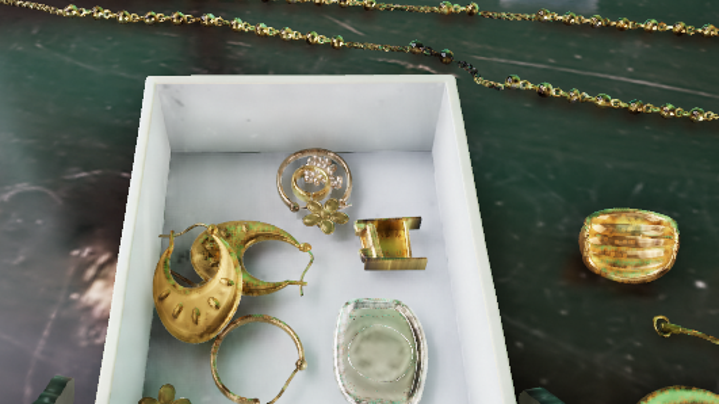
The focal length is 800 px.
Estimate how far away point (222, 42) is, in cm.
21.0
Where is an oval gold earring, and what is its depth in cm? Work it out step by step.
Position in the image: (649, 251)
Opposite edges: (628, 208), (628, 283)
Span in pixels = 283 − 208 = 75 px
Actual span ≈ 1.6 cm
Distance = focal length × actual span / span in pixels = 800 × 1.6 / 75 = 17.1 cm
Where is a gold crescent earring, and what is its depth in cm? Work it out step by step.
Position in the image: (222, 298)
Opposite edges: (153, 296), (240, 270)
Span in pixels = √((240 − 153)² + (296 − 270)²) = 91 px
Actual span ≈ 1.8 cm
Distance = focal length × actual span / span in pixels = 800 × 1.8 / 91 = 15.8 cm
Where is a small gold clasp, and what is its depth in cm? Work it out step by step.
Position in the image: (394, 251)
Opposite edges: (389, 218), (392, 270)
Span in pixels = √((392 − 389)² + (270 − 218)²) = 52 px
Actual span ≈ 1.1 cm
Distance = focal length × actual span / span in pixels = 800 × 1.1 / 52 = 16.9 cm
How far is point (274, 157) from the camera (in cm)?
18.4
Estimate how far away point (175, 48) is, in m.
0.209
